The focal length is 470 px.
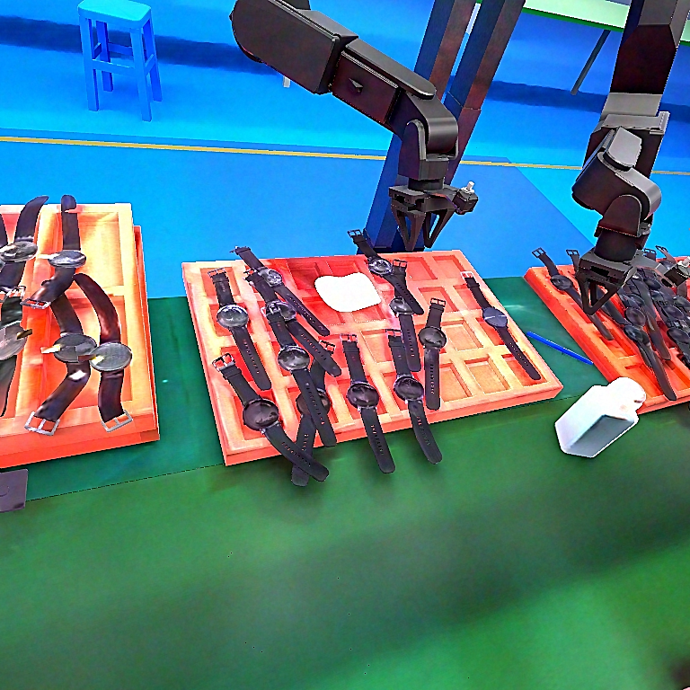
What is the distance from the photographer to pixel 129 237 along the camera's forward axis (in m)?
0.69

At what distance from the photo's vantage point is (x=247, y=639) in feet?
1.47

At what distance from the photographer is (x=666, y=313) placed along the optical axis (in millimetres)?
930

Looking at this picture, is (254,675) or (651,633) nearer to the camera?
(254,675)

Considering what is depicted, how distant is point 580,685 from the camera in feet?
1.60

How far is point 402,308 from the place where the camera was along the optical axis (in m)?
0.77

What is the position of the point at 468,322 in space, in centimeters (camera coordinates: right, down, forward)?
(20.8, -3.7, 78.6)

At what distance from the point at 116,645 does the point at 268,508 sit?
0.606 feet

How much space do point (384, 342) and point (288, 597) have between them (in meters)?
0.38

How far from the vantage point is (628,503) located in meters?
0.65

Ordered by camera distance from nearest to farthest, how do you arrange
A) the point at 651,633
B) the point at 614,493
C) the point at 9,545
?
the point at 9,545 < the point at 651,633 < the point at 614,493

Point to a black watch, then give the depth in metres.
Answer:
[561,283], 0.920 metres

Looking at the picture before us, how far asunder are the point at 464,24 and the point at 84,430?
34.25 inches

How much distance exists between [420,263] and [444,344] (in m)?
0.22

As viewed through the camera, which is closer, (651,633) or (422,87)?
(651,633)

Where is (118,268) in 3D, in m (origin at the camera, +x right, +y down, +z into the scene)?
(-0.326, -0.110, 0.669)

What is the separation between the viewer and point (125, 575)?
462mm

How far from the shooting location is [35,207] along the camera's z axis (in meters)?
0.68
